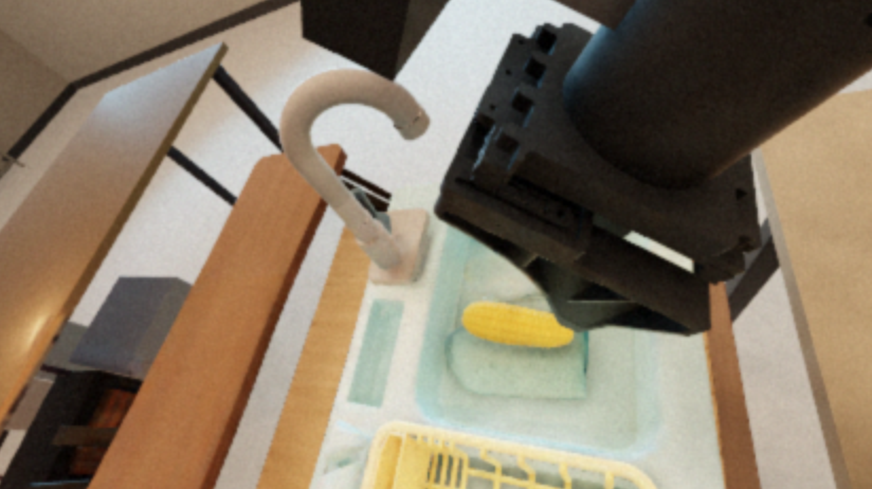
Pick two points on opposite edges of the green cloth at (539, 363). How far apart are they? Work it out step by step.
Actual span ≈ 11.3 cm
Opposite edges: (449, 360), (588, 365)
Apparent span = √((588 − 449)² + (365 − 360)²) = 139 px
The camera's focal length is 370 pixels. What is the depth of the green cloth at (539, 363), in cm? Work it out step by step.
Depth = focal length × actual span ÷ apparent span = 370 × 11.3 ÷ 139 = 30.1 cm
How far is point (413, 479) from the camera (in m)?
0.272
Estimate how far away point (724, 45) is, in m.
0.078
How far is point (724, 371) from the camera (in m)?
0.298
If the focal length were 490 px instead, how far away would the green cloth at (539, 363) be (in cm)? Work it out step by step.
Depth = focal length × actual span ÷ apparent span = 490 × 11.3 ÷ 139 = 39.8 cm
